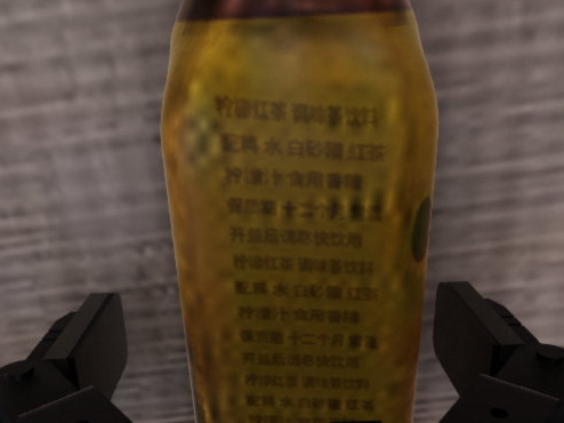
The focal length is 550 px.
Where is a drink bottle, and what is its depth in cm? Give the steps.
Location: (317, 174)
Edge pixels: (161, 118), (438, 134)
Size in pixels = √((438 - 161)² + (134 - 118)²) = 277 px
Actual size ≈ 5.4 cm
Depth = focal length × actual size / size in pixels = 550 × 5.4 / 277 = 10.7 cm
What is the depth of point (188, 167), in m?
0.107
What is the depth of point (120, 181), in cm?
16.7
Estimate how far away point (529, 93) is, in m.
0.156
